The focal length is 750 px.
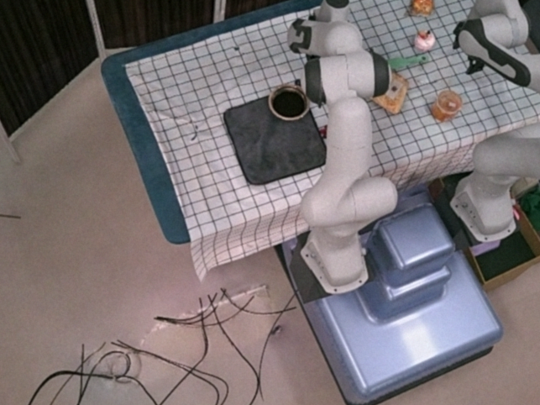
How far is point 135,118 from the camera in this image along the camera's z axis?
7.868 feet

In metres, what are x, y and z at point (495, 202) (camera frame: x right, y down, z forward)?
(0.670, -0.001, 2.239)

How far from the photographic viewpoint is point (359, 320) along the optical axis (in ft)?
8.340

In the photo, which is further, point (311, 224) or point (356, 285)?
point (356, 285)

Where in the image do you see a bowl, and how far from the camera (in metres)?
(295, 102), 2.439 metres

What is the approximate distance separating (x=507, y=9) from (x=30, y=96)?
5.773 feet

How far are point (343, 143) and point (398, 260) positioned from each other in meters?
0.604

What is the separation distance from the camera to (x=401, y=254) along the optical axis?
2.266 metres

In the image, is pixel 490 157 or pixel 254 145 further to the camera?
pixel 254 145

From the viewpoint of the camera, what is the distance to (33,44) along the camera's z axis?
2617 mm

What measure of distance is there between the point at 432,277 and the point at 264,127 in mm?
722

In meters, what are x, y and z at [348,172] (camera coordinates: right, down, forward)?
(0.191, -0.073, 1.838)

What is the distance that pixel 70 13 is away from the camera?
2.691 metres

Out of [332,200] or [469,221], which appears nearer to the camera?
[332,200]

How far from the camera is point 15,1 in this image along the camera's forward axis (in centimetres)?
239.4

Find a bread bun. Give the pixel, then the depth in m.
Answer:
(425, 5), 2.601 m

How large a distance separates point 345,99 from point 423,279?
0.858 m

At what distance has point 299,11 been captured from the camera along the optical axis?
260.7 centimetres

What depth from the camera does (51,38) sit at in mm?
2690
